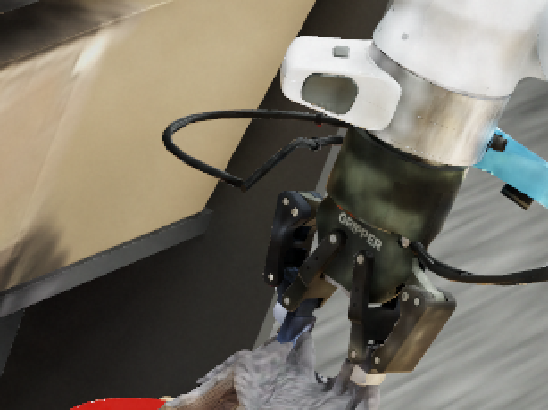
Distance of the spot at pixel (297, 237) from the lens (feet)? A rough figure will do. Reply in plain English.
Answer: In camera coordinates, the spot at pixel (297, 237) has a depth of 7 feet.
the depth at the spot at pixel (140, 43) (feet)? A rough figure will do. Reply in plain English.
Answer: The spot at pixel (140, 43) lies at roughly 10 feet from the camera.
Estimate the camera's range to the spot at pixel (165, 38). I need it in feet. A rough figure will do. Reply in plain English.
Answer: The spot at pixel (165, 38) has a depth from the camera of 10 feet.
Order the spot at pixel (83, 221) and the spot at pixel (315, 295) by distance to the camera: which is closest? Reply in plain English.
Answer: In this photo, of the spot at pixel (83, 221) and the spot at pixel (315, 295), the one closer to the camera is the spot at pixel (315, 295).
